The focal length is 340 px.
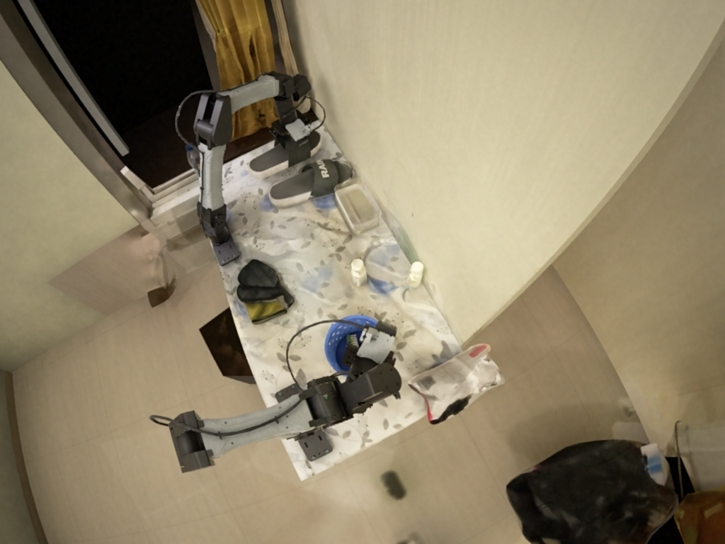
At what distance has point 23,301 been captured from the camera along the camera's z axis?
3.989 feet

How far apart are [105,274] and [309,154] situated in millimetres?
1288

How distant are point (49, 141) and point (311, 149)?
0.97m

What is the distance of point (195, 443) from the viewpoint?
478mm

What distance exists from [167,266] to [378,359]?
1.53m

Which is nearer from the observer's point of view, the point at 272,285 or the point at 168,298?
the point at 272,285

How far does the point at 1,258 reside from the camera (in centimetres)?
95.2

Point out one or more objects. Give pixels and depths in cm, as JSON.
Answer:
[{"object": "clear plastic container", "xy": [361, 205], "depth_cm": 103.7}, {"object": "plastic bag", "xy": [446, 384], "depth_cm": 76.9}, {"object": "grey slide", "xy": [282, 193], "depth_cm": 106.5}]

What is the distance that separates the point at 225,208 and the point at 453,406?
2.671ft

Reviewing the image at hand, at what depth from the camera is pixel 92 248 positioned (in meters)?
1.28

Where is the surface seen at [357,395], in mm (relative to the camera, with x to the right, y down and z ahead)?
(-8, 205, 545)

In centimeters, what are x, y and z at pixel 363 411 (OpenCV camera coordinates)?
(0.2, 25.7, 59.7)

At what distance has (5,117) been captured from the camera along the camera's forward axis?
59.2 centimetres

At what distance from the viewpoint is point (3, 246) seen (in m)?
0.92

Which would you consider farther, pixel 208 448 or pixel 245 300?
pixel 245 300

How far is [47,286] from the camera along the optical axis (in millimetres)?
1263

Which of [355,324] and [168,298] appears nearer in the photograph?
[355,324]

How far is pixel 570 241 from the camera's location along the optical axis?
46.6 cm
